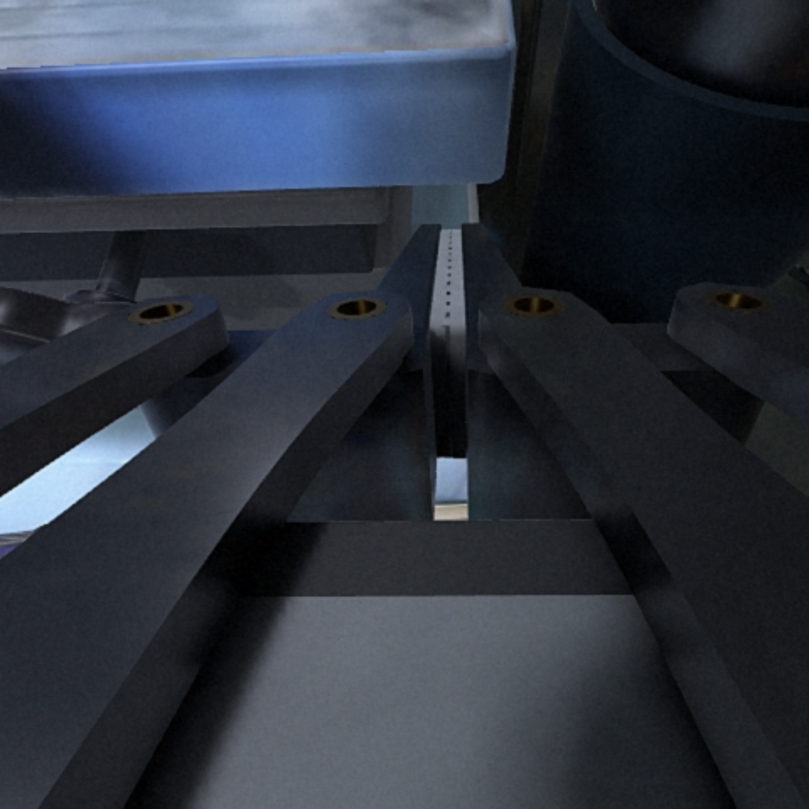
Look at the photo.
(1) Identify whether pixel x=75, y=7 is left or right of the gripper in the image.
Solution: left
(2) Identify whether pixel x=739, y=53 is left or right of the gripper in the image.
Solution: right
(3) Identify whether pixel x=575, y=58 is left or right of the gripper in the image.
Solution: right
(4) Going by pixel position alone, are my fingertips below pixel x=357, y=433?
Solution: no
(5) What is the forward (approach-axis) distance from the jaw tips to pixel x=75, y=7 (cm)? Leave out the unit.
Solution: 1.1
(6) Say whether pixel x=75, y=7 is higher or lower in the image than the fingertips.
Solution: higher
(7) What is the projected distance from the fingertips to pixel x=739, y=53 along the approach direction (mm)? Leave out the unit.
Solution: 76
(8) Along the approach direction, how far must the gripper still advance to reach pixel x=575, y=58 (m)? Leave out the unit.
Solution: 0.123
